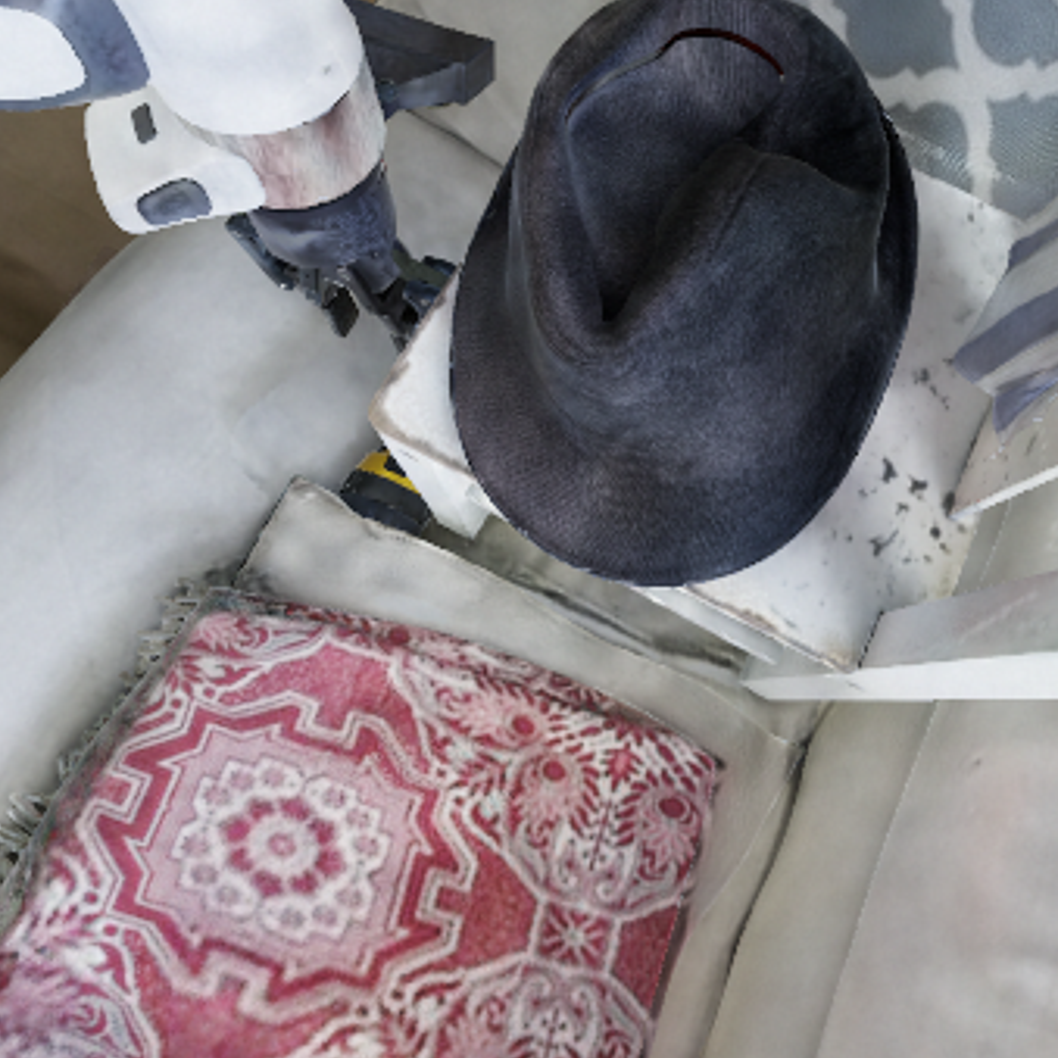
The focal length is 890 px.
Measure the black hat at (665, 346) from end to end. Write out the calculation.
Actual size: about 24.5 cm
Edges: (577, 568), (802, 6)
Size in the image = sqrt((802 - 577)^2 + (568 - 6)^2) = 605 px
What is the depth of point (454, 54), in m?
0.44
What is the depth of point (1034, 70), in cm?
60.6
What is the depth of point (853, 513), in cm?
43.1
